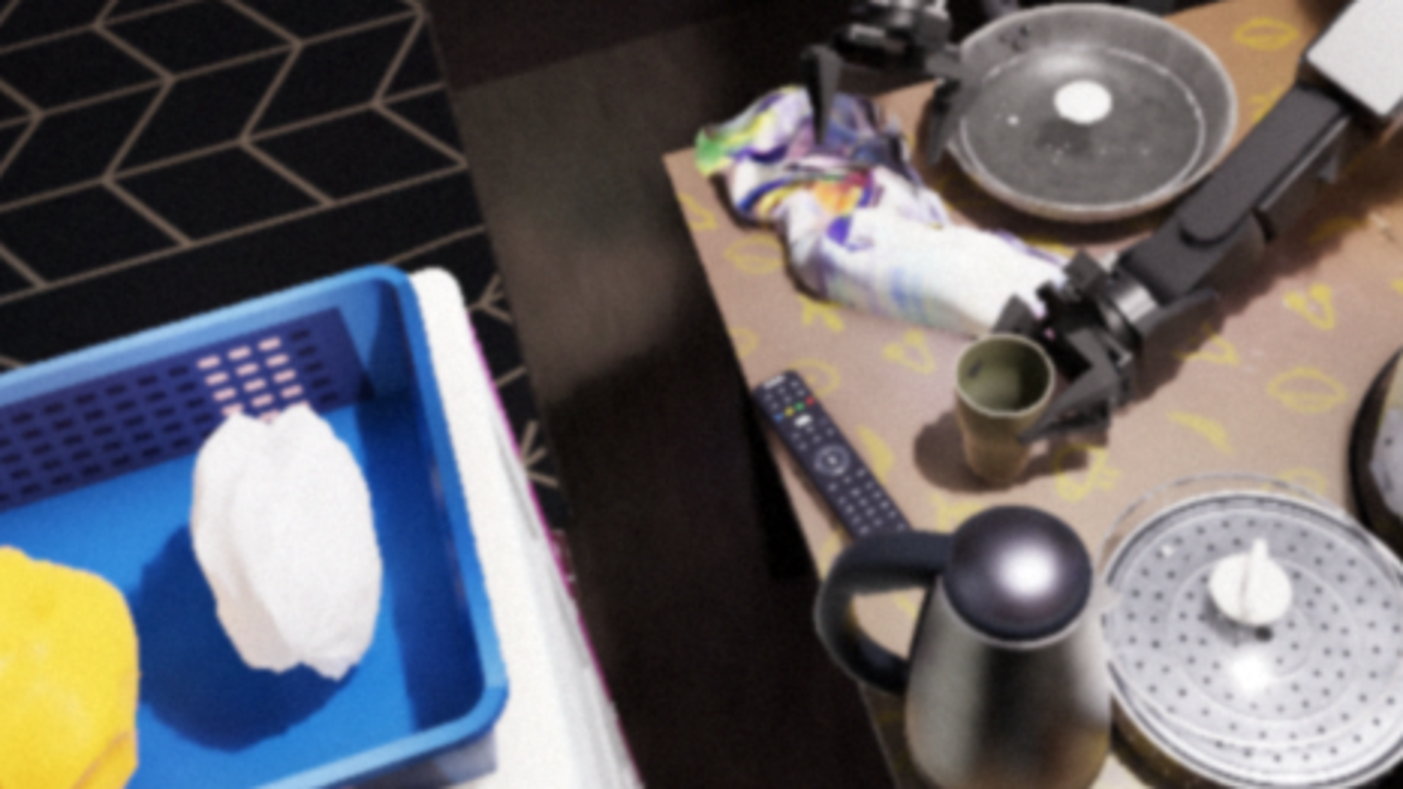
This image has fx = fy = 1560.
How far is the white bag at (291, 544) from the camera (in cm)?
72.7
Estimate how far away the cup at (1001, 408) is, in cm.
118.3
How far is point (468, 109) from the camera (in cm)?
271.2
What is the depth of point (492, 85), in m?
2.748
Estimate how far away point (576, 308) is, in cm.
239.8
